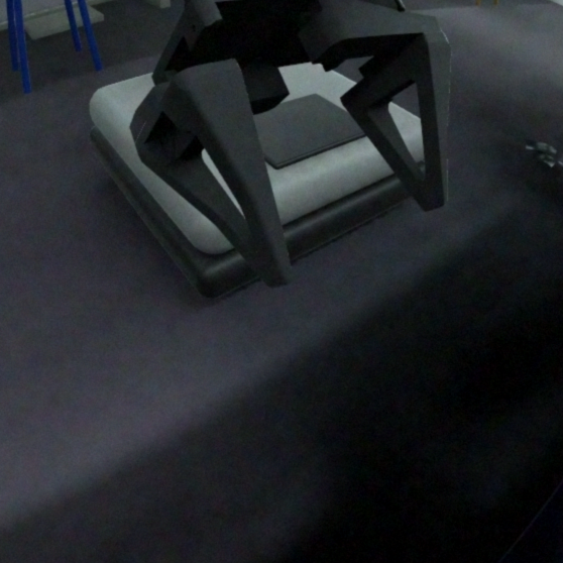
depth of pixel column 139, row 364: 0.621 m
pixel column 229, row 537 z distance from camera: 0.477 m
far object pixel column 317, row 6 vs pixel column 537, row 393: pixel column 537, row 393
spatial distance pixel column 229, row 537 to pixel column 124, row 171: 0.586 m
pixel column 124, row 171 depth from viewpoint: 0.744 m
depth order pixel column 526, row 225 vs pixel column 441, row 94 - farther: pixel column 526, row 225
